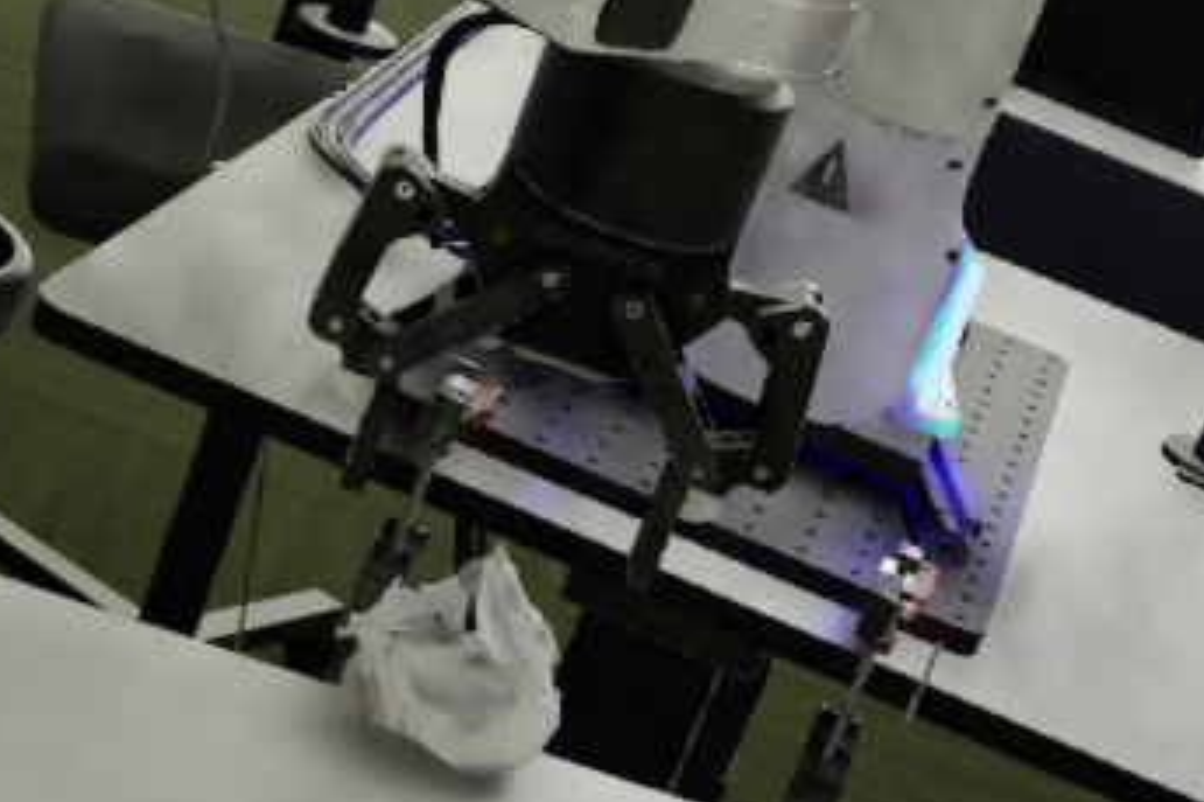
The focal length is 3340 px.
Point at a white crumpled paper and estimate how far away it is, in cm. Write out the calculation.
Location: (467, 705)
Edge pixels: (419, 592), (479, 773)
Size in the image = √((479 − 419)² + (773 − 592)²) = 191 px
Actual size ≈ 5.8 cm
Depth = focal length × actual size / size in the image = 3340 × 5.8 / 191 = 101.4 cm
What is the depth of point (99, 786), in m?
0.953
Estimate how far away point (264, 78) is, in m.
2.658
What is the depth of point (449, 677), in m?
1.013
